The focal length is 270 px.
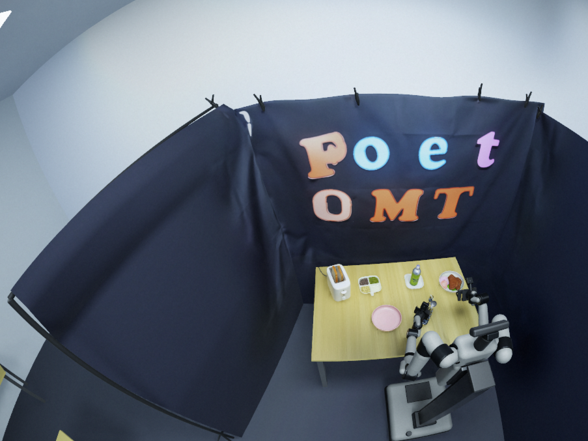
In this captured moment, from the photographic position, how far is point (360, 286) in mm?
1854

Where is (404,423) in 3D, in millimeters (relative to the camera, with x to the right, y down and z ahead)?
(776, 1466, 1411)

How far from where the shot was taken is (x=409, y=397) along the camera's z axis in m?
1.558

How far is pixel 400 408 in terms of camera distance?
4.946 ft

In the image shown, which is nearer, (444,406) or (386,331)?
(444,406)

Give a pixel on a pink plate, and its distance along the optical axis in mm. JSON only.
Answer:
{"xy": [387, 313], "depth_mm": 1647}

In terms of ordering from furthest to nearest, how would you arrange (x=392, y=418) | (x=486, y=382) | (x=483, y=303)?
(x=392, y=418) → (x=483, y=303) → (x=486, y=382)

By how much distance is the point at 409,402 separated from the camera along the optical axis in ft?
5.007

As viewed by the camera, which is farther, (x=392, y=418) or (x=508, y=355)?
(x=392, y=418)

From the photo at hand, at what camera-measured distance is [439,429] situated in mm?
1295

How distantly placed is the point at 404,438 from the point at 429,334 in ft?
3.712

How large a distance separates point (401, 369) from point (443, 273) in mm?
964

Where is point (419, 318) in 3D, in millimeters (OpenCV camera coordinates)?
(737, 587, 1381)

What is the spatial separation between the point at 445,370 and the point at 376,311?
0.713 m

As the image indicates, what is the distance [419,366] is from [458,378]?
8.47 inches

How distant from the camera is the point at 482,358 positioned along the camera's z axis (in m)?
0.843

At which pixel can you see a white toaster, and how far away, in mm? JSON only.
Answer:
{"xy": [338, 287], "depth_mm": 1710}

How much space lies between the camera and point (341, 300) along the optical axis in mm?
1787

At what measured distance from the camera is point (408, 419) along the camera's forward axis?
1.427 meters
